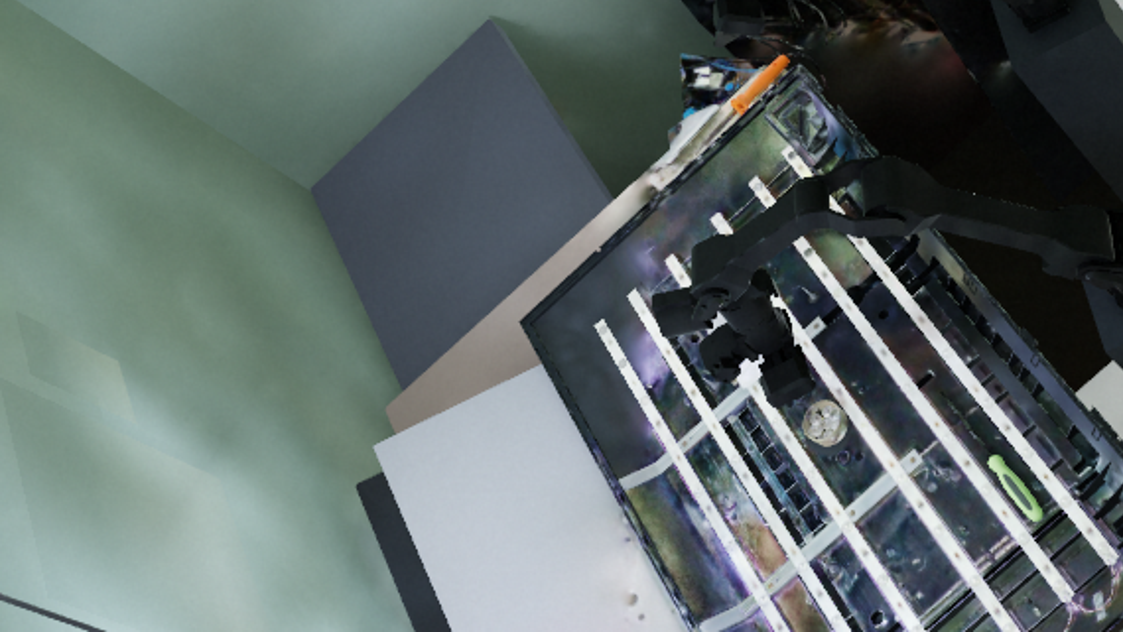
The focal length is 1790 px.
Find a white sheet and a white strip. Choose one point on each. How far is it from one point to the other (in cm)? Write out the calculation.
White sheet: pixel (503, 540), depth ≈ 238.9 cm
White strip: pixel (899, 292), depth ≈ 233.6 cm
Gap in the image plane ≈ 62.2 cm
Depth gap = 238.9 - 233.6 = 5.3 cm
Total distance = √(gap in the image plane² + depth gap²) = √(62.2² + 5.3²) = 62.4 cm
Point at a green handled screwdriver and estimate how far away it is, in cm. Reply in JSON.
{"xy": [1025, 503], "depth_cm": 208.2}
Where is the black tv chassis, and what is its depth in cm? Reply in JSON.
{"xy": [980, 321], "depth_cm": 225.8}
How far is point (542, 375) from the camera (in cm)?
258.1
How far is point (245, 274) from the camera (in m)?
2.87
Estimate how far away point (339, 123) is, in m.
3.38
